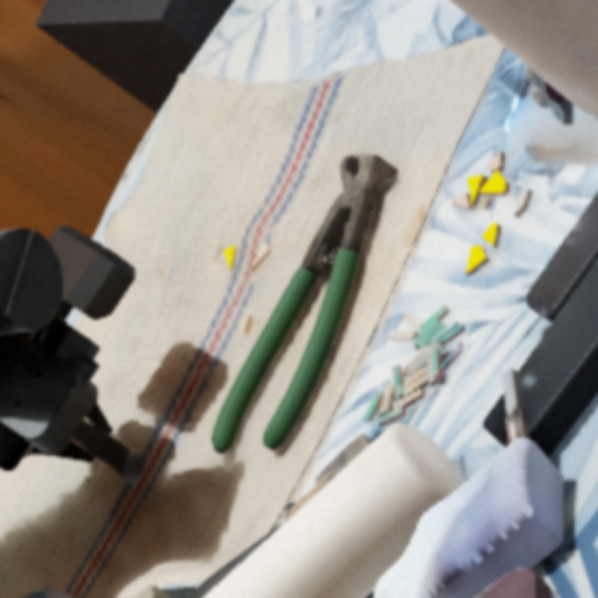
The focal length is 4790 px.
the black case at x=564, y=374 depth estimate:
2.56 m
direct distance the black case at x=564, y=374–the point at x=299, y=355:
0.26 m
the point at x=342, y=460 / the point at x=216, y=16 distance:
0.52 m
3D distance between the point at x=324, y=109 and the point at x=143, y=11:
0.25 m
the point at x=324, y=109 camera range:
2.89 m
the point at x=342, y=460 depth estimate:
2.67 m
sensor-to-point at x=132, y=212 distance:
2.97 m
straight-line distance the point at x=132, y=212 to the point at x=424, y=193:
0.26 m
